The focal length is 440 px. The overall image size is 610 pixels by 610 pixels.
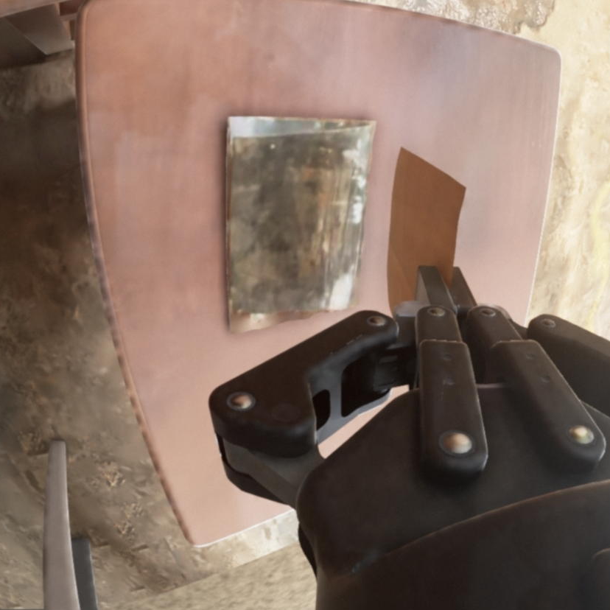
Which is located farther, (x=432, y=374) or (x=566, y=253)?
(x=566, y=253)

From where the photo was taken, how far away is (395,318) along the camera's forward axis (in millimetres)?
134

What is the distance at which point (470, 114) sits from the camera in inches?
11.45

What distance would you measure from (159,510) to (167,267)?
0.946m

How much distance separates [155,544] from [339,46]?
118.8 cm

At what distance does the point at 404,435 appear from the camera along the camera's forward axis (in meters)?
0.085

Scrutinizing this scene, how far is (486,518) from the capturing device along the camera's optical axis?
4.4 cm

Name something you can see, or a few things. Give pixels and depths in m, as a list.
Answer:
- thin rectangular sheet [269,224]: 0.250 m

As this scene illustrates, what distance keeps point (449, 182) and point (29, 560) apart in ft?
4.115

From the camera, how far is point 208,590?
3.952 feet

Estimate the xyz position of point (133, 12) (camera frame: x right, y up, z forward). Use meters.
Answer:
(-0.088, 0.136, 0.168)

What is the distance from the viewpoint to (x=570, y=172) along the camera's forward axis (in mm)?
1158

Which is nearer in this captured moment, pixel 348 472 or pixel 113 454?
pixel 348 472

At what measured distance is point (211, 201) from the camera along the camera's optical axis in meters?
0.230

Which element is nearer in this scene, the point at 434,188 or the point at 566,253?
the point at 434,188

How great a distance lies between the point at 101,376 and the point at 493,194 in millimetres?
722

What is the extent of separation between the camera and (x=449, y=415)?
0.081m

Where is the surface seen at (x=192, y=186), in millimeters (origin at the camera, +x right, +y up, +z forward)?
(-60, 61, 221)
